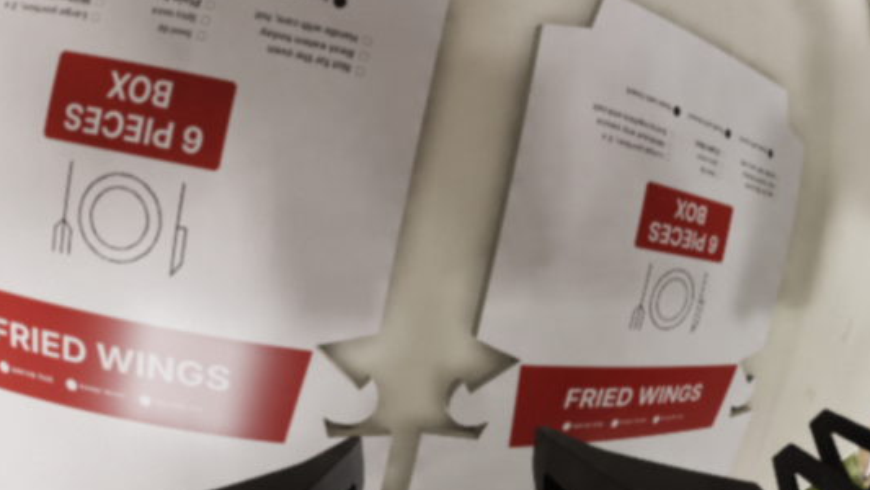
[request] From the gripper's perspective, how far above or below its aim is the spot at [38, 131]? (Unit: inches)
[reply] 3.6 in up
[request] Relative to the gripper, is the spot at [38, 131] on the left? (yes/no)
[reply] yes
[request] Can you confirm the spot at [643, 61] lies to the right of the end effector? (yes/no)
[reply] yes
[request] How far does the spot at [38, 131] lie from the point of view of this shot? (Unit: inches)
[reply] 5.4 in
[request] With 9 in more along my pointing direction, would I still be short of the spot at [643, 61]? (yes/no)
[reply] no
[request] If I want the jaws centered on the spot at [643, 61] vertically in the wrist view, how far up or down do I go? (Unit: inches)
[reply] 4.8 in up
